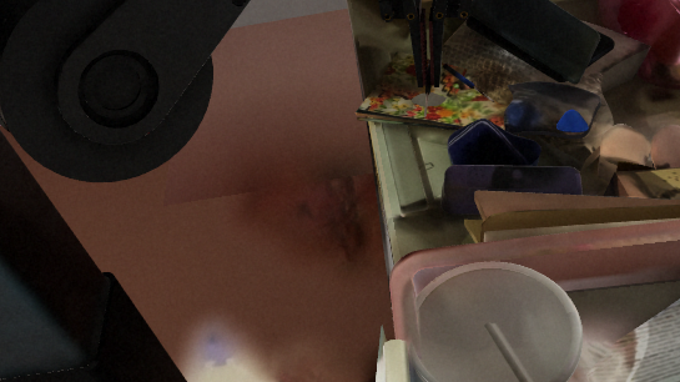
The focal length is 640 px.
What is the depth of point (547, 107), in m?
0.57
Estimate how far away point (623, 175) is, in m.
0.49
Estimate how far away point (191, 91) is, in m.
0.21
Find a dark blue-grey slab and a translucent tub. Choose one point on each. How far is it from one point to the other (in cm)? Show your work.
Dark blue-grey slab: pixel (542, 30), depth ≈ 62.5 cm
Translucent tub: pixel (453, 355), depth ≈ 30.9 cm
Offset in the image plane ≈ 27.9 cm
Depth offset = 62.5 - 30.9 = 31.6 cm
Total distance = √(offset in the image plane² + depth offset²) = √(27.9² + 31.6²) = 42.2 cm
